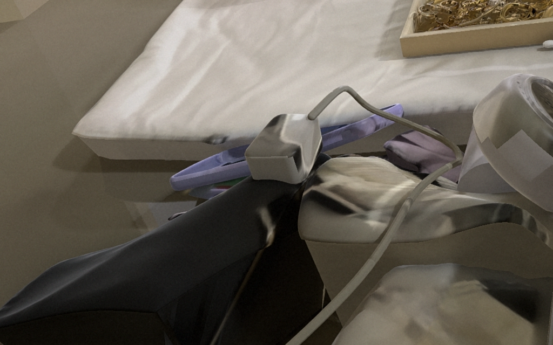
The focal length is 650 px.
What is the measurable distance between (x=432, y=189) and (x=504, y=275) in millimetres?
54

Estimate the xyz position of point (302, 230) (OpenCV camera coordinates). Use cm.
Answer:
(1.1, 2.5, 28.5)

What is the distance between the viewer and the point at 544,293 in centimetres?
26.7

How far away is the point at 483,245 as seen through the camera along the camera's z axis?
10.87 inches

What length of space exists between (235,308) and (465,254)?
0.117 metres

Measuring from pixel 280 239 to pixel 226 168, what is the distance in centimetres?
10.5

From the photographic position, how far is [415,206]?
28.2cm

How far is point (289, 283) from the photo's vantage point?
13.50 inches

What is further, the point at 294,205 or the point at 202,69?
the point at 202,69

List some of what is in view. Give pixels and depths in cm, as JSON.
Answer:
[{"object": "beige cord", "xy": [388, 236], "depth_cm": 26.0}, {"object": "white charger", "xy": [266, 156], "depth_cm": 33.1}, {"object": "lilac shallow case", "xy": [205, 171], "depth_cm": 42.3}]

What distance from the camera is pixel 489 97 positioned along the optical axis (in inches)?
11.89

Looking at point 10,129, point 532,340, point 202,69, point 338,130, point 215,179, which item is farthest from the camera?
point 10,129

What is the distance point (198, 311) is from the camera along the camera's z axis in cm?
31.3

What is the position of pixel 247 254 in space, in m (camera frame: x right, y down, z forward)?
(-0.014, 0.039, 0.313)

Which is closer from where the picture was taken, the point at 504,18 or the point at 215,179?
the point at 215,179

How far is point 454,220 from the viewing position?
0.266 metres

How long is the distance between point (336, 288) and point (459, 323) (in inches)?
2.60

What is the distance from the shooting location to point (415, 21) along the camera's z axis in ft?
1.698
